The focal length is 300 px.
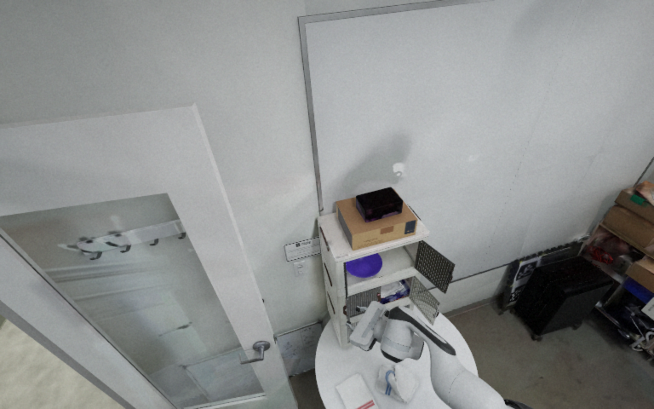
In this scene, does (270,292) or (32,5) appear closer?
(32,5)

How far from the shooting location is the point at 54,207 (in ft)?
3.06

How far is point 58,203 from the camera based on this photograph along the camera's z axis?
0.93 m

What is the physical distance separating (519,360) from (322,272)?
1.85m

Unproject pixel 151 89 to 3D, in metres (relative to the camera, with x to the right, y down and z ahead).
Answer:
(-0.595, -0.390, 1.008)

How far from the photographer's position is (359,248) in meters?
1.33

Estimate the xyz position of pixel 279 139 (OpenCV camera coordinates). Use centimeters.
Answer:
(-19.8, -27.2, 124.6)

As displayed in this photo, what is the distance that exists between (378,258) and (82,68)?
141.7 centimetres

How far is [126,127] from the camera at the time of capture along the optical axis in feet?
2.69

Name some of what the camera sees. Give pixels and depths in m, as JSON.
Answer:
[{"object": "black container", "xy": [374, 210], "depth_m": 1.282}, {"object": "cabinet tier", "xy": [423, 257], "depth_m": 1.437}, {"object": "white towel", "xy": [354, 387], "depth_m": 1.621}, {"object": "brown cardboard box", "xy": [362, 230], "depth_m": 1.286}]

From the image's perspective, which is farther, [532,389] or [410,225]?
[532,389]

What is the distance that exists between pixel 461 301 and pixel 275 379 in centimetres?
169.3

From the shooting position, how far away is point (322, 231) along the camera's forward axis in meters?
1.44

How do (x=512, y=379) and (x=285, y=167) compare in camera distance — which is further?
(x=512, y=379)

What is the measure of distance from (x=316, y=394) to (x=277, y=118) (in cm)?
210.8

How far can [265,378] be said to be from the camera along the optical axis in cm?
182.5

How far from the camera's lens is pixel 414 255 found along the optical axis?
1.58 meters

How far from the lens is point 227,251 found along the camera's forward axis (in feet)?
3.79
